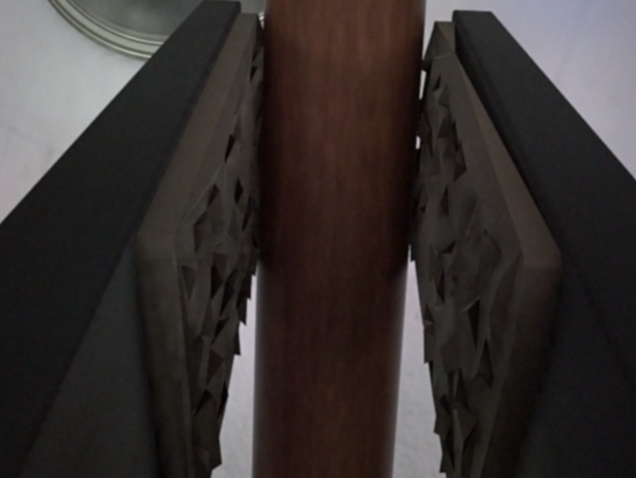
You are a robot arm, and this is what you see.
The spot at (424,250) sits 70mm from the camera.
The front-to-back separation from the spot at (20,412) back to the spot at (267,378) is 53mm.
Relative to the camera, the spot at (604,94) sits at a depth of 187mm.
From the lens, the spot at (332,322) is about 75mm away.
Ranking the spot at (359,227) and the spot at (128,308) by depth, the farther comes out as the spot at (359,227).
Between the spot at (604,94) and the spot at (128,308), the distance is 176mm.
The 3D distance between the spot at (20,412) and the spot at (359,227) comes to 49mm.
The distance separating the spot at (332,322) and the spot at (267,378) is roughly 11mm.
